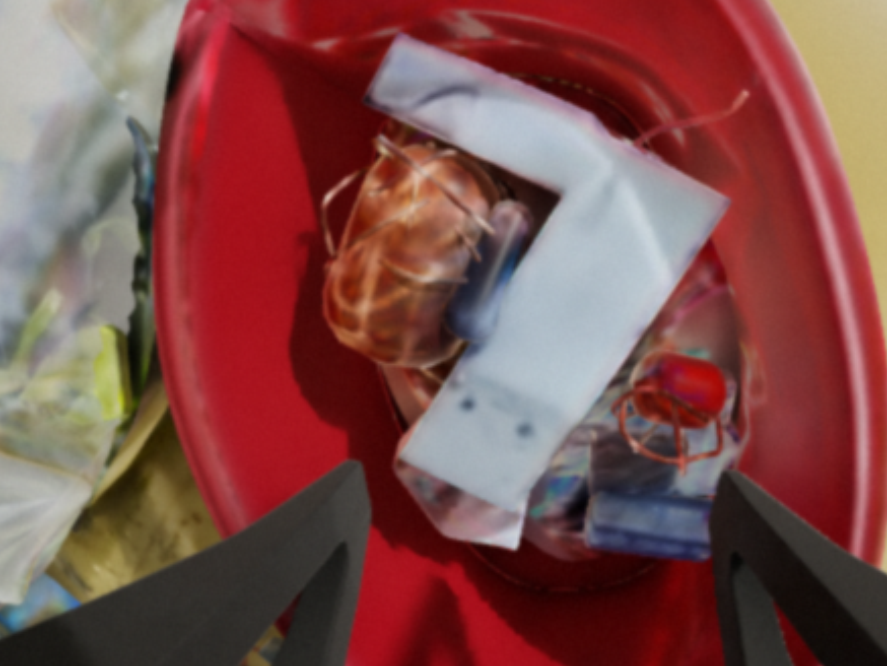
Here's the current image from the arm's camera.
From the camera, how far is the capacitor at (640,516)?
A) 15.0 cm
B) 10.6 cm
A) 15.0 cm
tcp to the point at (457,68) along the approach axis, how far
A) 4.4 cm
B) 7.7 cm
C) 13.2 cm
A) 4.4 cm
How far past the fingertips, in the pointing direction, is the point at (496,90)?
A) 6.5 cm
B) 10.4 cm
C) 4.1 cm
C) 4.1 cm
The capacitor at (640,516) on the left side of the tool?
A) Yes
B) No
B) No
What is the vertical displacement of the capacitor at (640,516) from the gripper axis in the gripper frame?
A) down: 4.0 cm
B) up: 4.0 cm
A) down: 4.0 cm
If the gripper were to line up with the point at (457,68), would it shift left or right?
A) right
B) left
B) left
